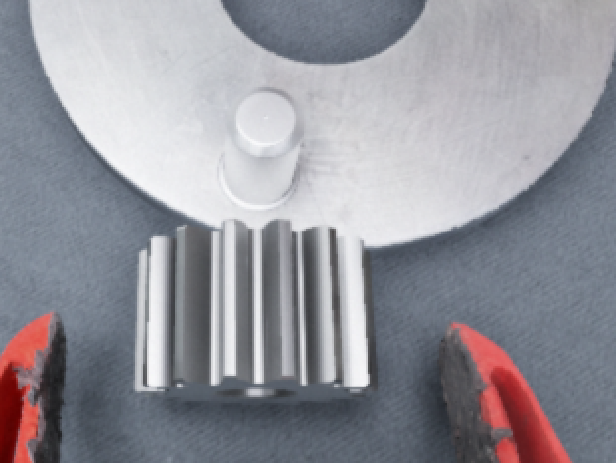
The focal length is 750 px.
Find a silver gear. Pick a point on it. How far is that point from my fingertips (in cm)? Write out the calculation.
Where the fingertips would meet: pixel (260, 348), depth ≈ 13.1 cm
Silver gear: pixel (201, 344), depth ≈ 11.9 cm
Ahead = object depth - fingertip depth = 11.9 - 13.1 = -1.2 cm
Right of the fingertips ≈ -1.0 cm
Down from the fingertips ≈ -0.2 cm
Total distance = √(ahead² + right² + down²) = √((-1.2)² + (-1.0)² + (-0.2)²) = 1.6 cm
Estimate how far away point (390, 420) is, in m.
0.152
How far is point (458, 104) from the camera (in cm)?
16.4
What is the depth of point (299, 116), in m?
0.136
